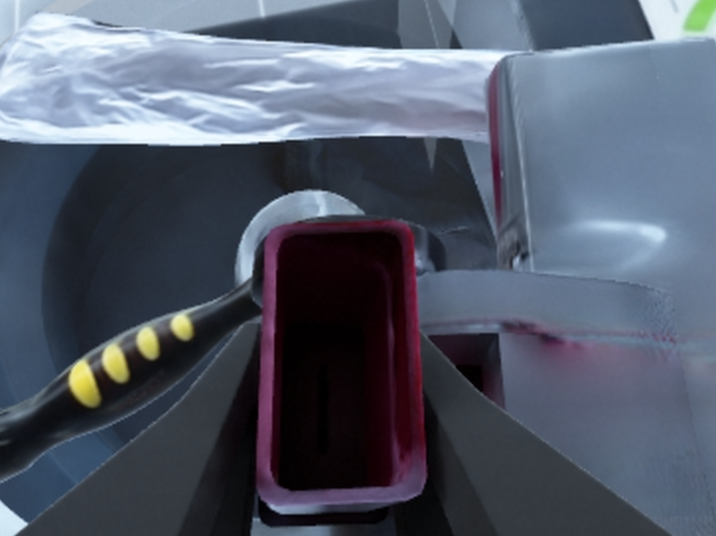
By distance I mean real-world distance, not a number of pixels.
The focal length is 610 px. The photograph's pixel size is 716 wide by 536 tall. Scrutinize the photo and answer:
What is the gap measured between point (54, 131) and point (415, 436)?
305 millimetres

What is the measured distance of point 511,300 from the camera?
0.471 feet

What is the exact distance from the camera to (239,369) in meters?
0.090

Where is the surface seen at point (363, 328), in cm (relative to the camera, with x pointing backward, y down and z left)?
(-11.9, 1.2, 0.0)

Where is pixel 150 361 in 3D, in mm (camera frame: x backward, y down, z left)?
(-245, 40, 87)

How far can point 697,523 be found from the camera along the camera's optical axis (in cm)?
13.6

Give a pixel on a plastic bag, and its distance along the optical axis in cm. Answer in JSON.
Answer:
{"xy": [275, 101], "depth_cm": 31.3}

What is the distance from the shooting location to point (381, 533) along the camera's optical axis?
129 mm

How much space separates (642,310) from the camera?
15.2cm

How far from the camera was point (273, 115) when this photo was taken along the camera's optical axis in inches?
12.30

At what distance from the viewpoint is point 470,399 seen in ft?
0.256

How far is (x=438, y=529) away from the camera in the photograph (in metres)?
0.095
